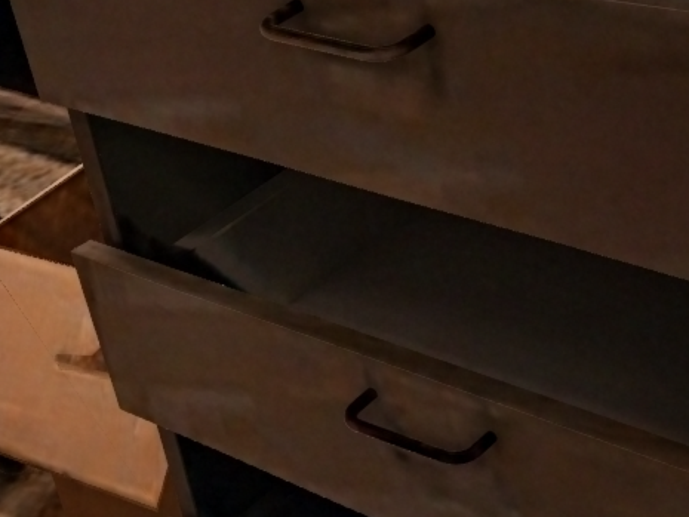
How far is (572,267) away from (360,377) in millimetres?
288

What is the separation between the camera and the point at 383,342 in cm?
97.9

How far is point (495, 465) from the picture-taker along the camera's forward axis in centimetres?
93.8

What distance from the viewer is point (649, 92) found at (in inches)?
29.31

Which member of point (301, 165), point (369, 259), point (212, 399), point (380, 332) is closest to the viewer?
point (301, 165)

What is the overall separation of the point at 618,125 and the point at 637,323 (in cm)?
39.4

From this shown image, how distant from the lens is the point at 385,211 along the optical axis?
129.9 cm

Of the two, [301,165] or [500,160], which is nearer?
[500,160]

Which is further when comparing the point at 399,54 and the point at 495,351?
the point at 495,351

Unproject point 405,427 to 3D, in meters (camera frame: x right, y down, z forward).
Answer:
(0.036, 0.100, 0.978)

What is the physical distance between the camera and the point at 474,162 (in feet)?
2.77

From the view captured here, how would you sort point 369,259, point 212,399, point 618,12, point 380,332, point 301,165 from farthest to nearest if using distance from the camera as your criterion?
1. point 369,259
2. point 380,332
3. point 212,399
4. point 301,165
5. point 618,12

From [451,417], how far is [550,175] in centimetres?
19.1

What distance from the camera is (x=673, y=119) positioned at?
0.74 metres

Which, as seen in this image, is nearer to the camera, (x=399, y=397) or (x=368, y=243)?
(x=399, y=397)

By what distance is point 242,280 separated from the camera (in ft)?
3.91

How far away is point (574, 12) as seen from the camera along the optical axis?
75.1 cm

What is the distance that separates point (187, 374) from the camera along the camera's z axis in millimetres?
1114

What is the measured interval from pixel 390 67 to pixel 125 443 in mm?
567

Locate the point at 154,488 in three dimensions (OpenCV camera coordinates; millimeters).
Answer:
(-149, 180, 1293)

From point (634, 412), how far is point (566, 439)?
0.590 feet

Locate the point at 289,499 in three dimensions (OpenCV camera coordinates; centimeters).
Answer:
(-4.3, 18.9, 129.1)

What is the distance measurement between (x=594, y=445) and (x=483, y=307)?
32.4 centimetres
